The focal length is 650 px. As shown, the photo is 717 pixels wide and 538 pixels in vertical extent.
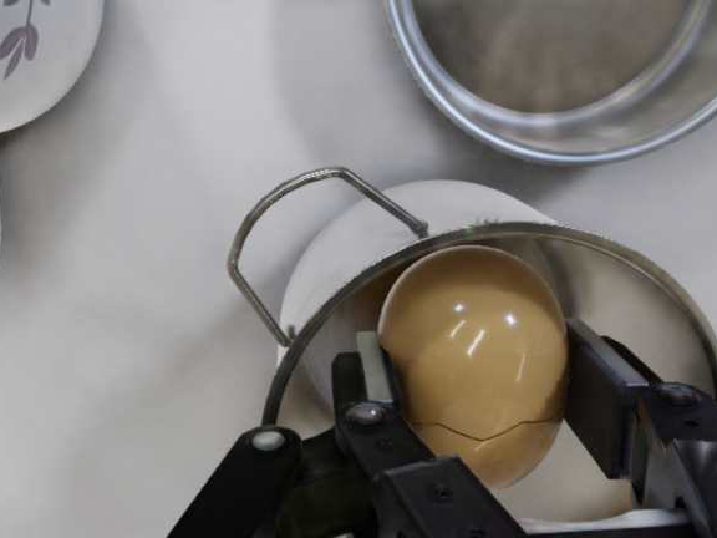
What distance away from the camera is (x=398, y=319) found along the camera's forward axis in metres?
0.145

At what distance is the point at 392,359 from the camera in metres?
0.147

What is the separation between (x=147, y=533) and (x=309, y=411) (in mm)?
72

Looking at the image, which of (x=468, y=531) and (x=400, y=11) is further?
(x=400, y=11)

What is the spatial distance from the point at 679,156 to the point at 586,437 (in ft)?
0.301

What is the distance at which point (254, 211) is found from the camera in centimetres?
12.4

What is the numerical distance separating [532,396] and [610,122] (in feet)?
0.278

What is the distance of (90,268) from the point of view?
0.185 m

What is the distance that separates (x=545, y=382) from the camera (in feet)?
0.463

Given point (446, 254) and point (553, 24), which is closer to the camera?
point (446, 254)

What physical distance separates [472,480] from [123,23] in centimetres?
14.2

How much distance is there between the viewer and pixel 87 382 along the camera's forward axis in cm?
19.5

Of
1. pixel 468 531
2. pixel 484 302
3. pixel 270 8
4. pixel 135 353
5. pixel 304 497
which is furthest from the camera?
pixel 135 353

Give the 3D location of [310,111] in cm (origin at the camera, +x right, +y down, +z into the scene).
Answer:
(-1.3, -4.3, 17.8)

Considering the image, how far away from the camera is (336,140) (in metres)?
0.181

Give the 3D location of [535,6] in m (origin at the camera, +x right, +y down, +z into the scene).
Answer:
(0.046, -0.069, 0.175)

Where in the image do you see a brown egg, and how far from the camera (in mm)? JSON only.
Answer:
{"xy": [462, 324], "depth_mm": 136}

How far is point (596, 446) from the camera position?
0.142m
